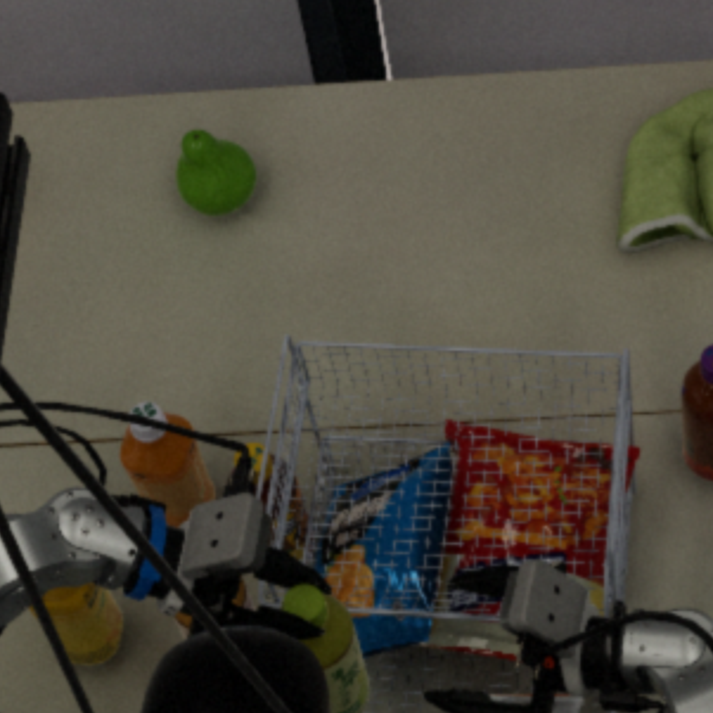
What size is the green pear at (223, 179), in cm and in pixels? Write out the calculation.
True span ~ 7.7 cm
Opposite edges: (178, 162), (253, 191)
Span in pixels = sqrt((253 - 178)**2 + (191 - 162)**2) = 80 px
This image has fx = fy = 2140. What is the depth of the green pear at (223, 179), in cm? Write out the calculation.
Distance = focal length * true span / span in pixels = 2140 * 7.7 / 80 = 206.0 cm
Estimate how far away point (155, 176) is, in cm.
210.3
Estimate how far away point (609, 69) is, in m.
2.12
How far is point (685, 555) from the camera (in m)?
1.81
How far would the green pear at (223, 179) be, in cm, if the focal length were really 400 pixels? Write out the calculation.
Distance = focal length * true span / span in pixels = 400 * 7.7 / 80 = 38.5 cm
